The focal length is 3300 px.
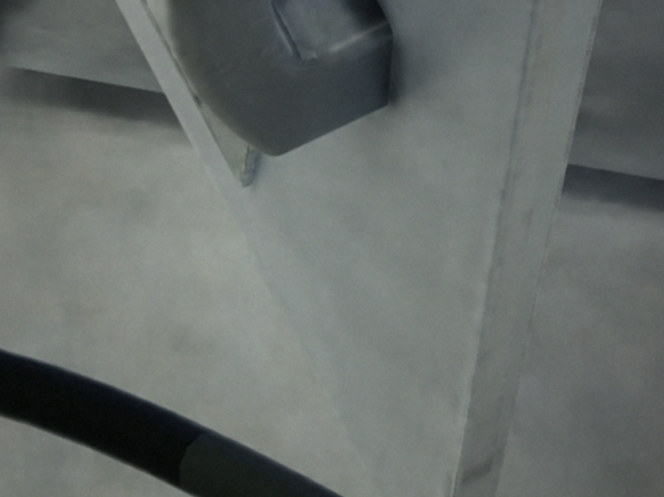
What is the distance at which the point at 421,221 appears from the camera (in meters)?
0.45

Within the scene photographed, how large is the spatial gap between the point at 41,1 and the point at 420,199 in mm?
479

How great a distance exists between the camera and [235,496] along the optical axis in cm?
25.3

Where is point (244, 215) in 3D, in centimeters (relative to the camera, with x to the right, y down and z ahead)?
(-1.6, -0.6, 60.2)

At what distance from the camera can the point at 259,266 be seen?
0.61 meters

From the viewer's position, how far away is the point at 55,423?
266 millimetres

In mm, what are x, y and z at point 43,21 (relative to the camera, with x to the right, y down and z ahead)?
(-81, -64, 922)

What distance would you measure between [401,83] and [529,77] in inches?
2.42

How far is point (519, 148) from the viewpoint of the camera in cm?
38.2

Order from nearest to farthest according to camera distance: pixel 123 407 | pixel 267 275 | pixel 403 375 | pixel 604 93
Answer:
pixel 123 407 → pixel 403 375 → pixel 267 275 → pixel 604 93

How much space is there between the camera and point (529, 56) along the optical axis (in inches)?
13.97

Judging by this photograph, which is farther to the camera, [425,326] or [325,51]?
[425,326]

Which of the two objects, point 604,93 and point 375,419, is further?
point 604,93

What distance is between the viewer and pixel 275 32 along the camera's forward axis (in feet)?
1.29

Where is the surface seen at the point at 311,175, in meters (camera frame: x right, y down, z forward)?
(-0.003, -0.011, 0.515)

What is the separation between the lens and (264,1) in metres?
0.38

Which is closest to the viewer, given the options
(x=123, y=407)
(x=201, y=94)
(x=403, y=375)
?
(x=123, y=407)

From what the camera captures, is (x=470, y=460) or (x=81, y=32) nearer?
(x=470, y=460)

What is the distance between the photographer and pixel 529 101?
0.37m

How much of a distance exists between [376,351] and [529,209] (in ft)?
0.43

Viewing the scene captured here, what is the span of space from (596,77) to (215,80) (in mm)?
500

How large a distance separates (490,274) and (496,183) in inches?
1.18

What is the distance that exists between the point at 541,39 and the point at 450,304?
0.358 feet
